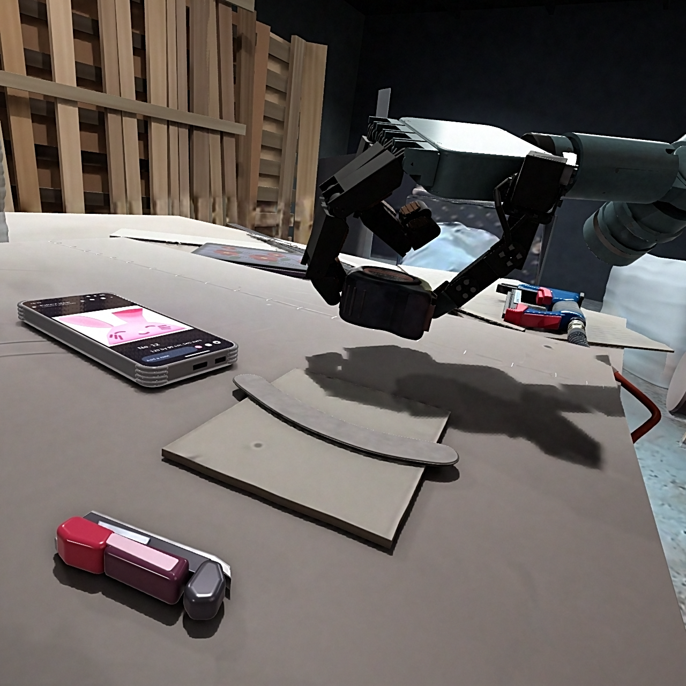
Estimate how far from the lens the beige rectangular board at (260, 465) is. ~0.215 metres
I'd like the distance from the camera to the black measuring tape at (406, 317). ~0.323 metres
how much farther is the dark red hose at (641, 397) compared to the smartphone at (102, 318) ~0.159 metres
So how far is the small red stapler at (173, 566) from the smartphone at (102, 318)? ~0.249 metres
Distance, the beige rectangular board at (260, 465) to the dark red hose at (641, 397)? ~0.456 metres
